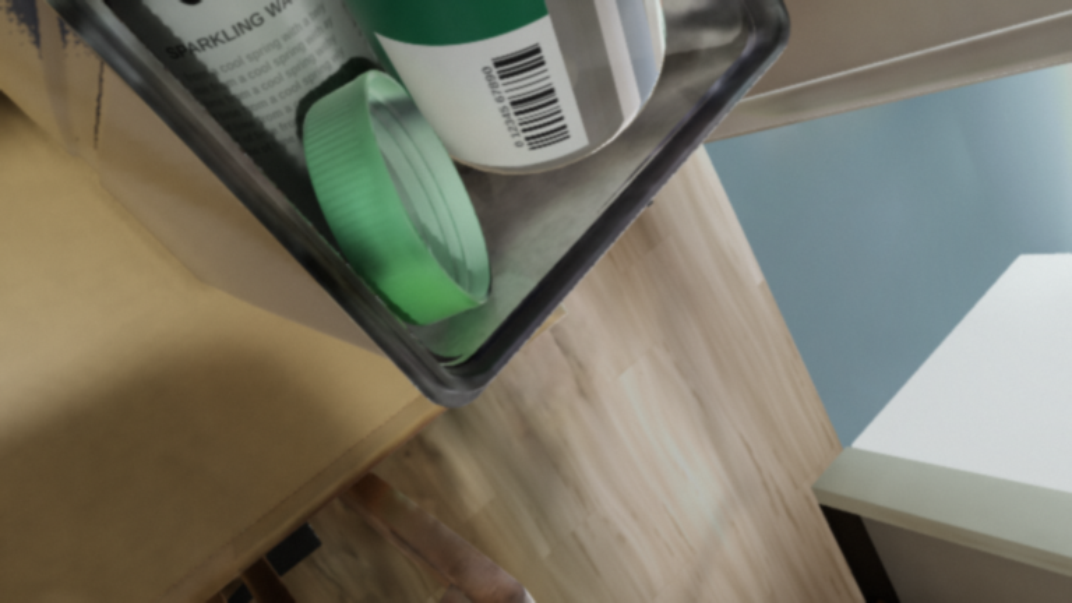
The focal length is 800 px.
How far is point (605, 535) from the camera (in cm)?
158.9
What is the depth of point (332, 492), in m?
0.525
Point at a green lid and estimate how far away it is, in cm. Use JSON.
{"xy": [418, 235], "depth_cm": 16.8}
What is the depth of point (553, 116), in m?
0.198
